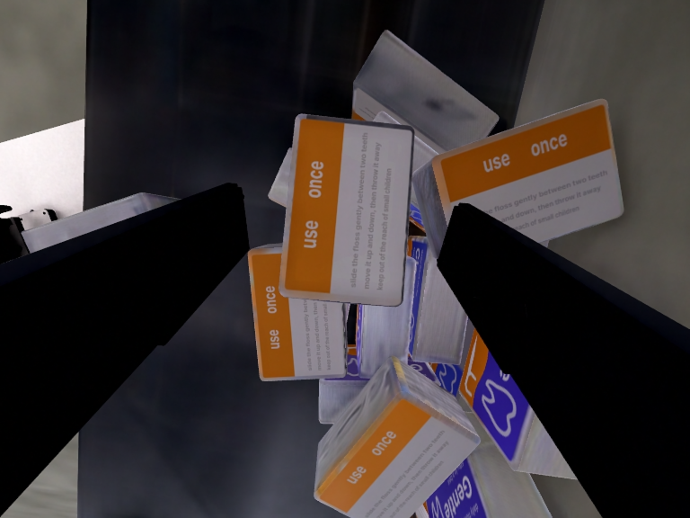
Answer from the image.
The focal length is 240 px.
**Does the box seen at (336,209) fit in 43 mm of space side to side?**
no

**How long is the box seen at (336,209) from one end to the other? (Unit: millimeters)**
85 mm or so.

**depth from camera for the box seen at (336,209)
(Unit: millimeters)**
108 mm or so.

